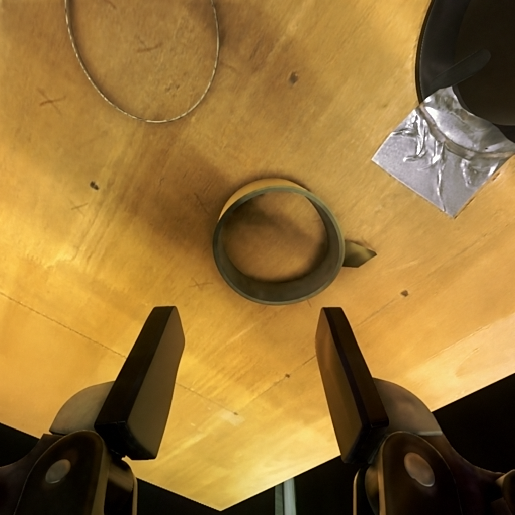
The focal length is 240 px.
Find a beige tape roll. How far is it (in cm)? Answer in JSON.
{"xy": [290, 295], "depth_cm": 16.8}
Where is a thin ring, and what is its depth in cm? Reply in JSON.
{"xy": [73, 39], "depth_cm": 12.5}
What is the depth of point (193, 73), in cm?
13.0
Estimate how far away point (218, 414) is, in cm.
27.0
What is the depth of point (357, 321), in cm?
20.1
